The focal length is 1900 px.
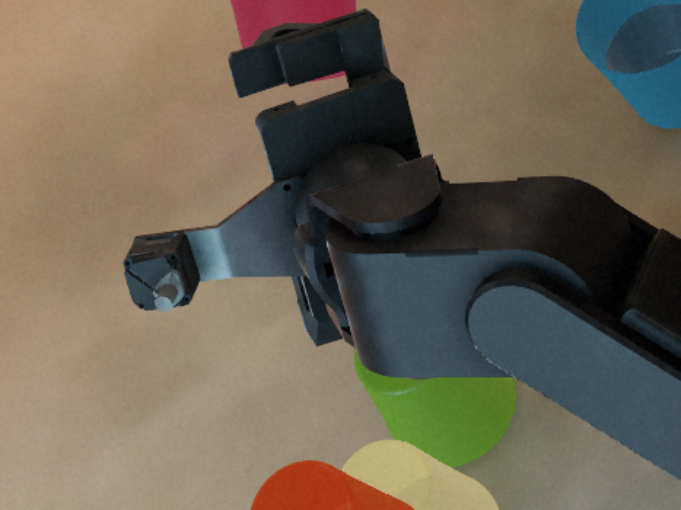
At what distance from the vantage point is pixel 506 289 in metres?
0.698

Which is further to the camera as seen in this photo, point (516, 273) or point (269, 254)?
point (269, 254)

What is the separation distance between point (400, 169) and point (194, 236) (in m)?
0.106

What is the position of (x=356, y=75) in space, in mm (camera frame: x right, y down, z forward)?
(7, -79, 829)

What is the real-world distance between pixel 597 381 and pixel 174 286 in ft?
0.647

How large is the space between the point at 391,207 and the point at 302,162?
0.297 ft

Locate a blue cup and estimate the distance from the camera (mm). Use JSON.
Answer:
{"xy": [664, 12], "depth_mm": 1120}

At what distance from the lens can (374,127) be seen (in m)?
0.820

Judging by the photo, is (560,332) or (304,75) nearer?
(560,332)

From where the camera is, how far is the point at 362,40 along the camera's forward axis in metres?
0.820

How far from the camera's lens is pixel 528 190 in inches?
29.19

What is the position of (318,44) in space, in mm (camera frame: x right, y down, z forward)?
(-9, -91, 822)

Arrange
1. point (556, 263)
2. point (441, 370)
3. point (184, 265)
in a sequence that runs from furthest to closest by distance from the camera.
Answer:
point (184, 265)
point (441, 370)
point (556, 263)

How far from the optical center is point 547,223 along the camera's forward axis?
2.350 ft

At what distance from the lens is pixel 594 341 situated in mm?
697

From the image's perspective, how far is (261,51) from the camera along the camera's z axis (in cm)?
82.3

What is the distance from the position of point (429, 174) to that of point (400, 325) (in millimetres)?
63

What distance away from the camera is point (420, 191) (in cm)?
74.4
